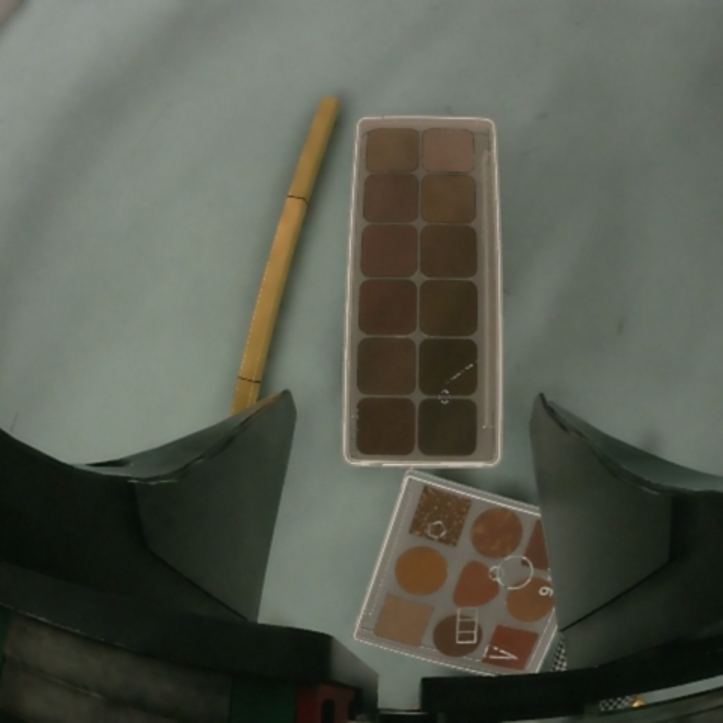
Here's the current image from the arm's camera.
| the brown eyeshadow palette @ x=410, y=336 span across (centimetres) | 5.2 |
| the gold pencil @ x=286, y=228 depth (from camera) (centimetres) | 16.7 |
| the brown eyeshadow palette @ x=410, y=336 observed depth (centimetres) | 15.8 |
| the gold pencil @ x=286, y=228 / the brown eyeshadow palette @ x=410, y=336 distance (centimetres) | 6.1 |
